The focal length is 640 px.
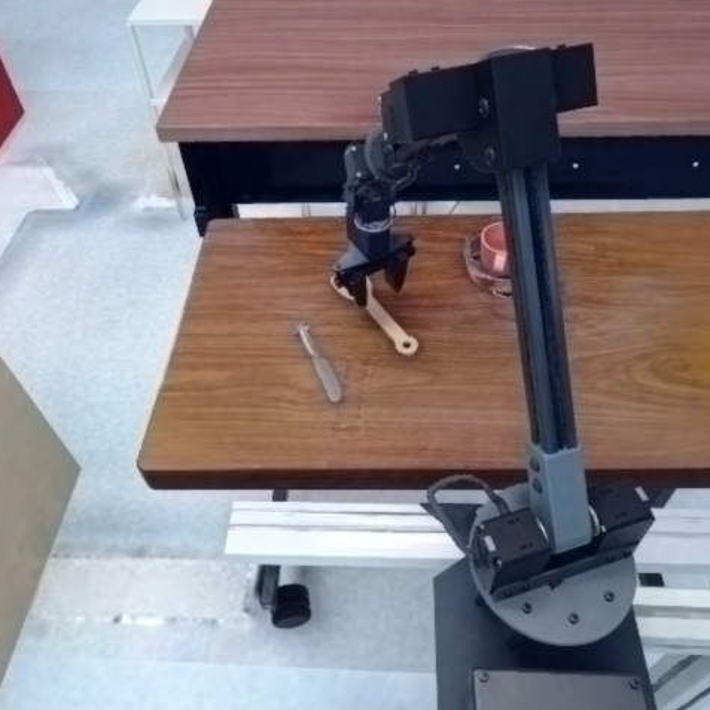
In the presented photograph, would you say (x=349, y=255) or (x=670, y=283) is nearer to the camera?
(x=349, y=255)

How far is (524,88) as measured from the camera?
29.6cm

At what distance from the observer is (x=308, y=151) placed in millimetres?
998

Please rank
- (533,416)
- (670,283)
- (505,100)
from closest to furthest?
1. (505,100)
2. (533,416)
3. (670,283)

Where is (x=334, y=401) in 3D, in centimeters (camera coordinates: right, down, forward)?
(-2.2, 4.7, 67.3)

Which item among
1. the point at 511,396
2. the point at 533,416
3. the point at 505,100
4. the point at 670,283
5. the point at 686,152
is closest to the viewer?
the point at 505,100

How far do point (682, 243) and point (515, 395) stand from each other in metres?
0.346

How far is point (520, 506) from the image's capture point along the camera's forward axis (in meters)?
0.439

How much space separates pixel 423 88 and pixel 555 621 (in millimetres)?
314

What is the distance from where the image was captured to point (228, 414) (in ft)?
2.201

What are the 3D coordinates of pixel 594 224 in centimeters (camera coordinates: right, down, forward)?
(32.2, -17.7, 84.5)

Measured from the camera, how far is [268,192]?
1.063 m

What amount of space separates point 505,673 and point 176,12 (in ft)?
5.441

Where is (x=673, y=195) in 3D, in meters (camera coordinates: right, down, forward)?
(0.531, -0.267, 1.046)

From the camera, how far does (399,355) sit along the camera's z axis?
71.2 cm

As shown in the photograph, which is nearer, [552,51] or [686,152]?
[552,51]

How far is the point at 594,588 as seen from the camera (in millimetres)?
404

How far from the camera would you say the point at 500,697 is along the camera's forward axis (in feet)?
1.303

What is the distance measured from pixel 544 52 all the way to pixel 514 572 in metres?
0.280

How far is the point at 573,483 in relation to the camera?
1.208 feet

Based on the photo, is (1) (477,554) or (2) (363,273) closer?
(1) (477,554)

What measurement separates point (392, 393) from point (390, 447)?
0.065 m

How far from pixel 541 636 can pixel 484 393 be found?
316 mm
